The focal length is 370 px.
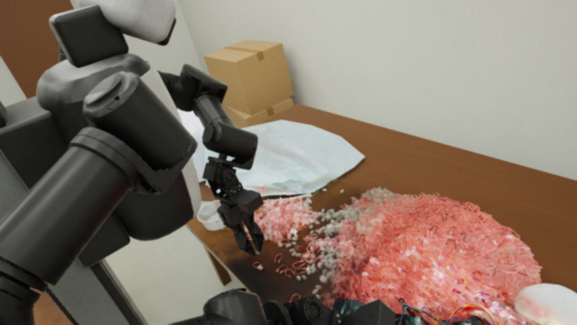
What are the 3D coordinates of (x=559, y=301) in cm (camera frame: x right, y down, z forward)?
(56.2, 28.8, 76.2)

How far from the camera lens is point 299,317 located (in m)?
0.49

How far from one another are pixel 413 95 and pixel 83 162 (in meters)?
1.83

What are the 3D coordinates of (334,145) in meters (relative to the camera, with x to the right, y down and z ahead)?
(0.191, -0.070, 1.516)

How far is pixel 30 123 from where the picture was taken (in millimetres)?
547

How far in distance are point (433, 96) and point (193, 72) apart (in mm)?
1298

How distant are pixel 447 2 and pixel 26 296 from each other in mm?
1727

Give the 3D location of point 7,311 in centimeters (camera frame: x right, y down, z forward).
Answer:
(-26.9, 14.2, 35.2)

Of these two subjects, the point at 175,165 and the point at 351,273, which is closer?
the point at 175,165

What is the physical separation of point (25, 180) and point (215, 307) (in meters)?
0.36

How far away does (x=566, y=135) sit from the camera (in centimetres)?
139.1

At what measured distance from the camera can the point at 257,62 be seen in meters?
2.68

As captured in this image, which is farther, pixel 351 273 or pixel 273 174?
pixel 273 174

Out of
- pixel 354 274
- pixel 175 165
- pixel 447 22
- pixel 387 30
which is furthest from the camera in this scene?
pixel 387 30

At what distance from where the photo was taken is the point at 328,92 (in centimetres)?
267.6

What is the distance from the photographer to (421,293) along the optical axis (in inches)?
32.28

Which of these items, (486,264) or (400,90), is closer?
(486,264)

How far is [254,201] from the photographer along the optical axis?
848mm

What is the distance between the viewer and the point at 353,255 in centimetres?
99.1

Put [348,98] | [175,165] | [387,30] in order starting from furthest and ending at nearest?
[348,98] > [387,30] > [175,165]

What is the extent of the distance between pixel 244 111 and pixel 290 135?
4.423 feet

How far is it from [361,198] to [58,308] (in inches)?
50.53

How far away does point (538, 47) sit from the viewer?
1339 millimetres
